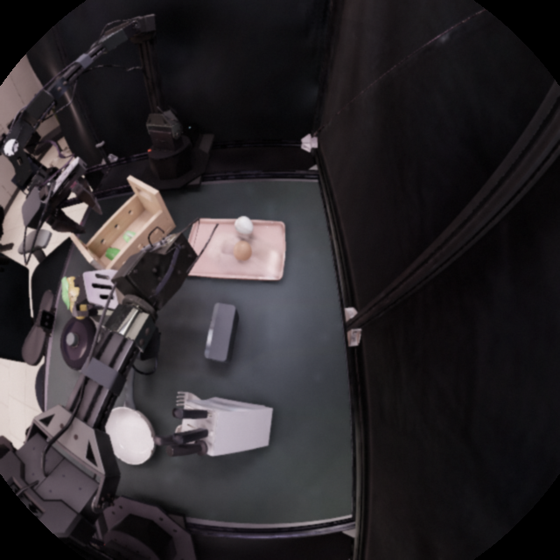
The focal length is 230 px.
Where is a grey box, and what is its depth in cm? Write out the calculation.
Location: (221, 325)
Endpoints: (217, 361), (227, 303)
Apparent size = √((227 - 217)² + (361 - 303)²) = 59 px
Actual size ≈ 10.1 cm
Depth = focal length × actual size / apparent size = 230 × 10.1 / 59 = 39.4 cm
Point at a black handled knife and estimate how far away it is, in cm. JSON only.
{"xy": [180, 436], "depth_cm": 20.9}
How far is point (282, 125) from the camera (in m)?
0.63
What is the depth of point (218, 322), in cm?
38.8
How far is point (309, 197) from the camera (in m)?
0.59
